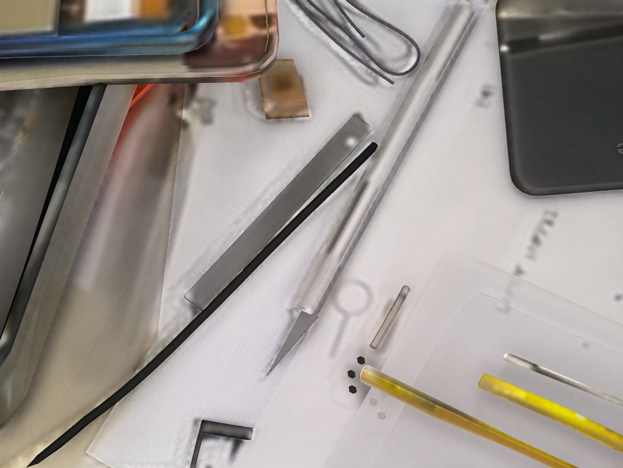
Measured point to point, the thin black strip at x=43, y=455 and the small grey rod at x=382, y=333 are 4 inches apart.
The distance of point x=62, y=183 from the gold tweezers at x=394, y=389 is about 5 inches.
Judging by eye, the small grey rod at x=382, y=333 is 30 inches from the camera.
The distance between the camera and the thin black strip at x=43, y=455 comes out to 29 inches.
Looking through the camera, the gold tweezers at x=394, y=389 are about 28 inches away.
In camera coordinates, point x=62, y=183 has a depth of 28 inches.
